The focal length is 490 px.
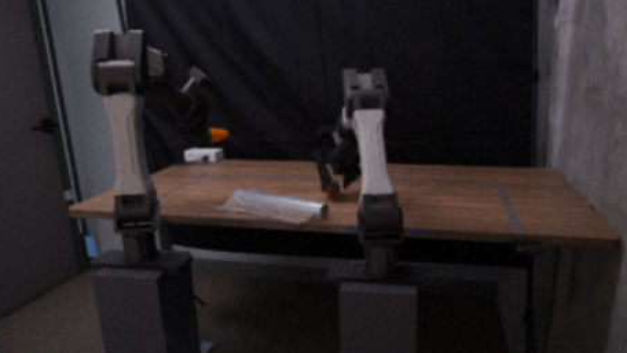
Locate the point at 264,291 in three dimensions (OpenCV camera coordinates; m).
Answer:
(-0.286, 0.683, 2.878)

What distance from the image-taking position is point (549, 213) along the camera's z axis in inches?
49.29

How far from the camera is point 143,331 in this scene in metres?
0.999

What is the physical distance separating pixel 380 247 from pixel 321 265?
2.092 m

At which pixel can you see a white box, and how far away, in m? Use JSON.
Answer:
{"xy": [215, 157], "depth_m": 2.005}

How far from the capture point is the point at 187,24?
1.990 meters

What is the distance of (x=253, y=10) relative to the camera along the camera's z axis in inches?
75.64

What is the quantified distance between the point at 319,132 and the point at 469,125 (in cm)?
70.4

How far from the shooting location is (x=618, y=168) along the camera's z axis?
113.2 cm

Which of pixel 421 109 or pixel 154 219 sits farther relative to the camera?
pixel 421 109

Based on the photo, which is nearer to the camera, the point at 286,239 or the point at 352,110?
the point at 352,110

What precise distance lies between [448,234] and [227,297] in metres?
1.943

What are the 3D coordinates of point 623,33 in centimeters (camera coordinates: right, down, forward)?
(74.2, -34.2, 114.6)

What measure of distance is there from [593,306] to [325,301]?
1.676 m

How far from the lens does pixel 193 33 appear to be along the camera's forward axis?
1.993 meters

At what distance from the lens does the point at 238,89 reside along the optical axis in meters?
2.003

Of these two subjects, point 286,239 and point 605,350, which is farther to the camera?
point 286,239

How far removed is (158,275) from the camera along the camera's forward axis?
3.208ft
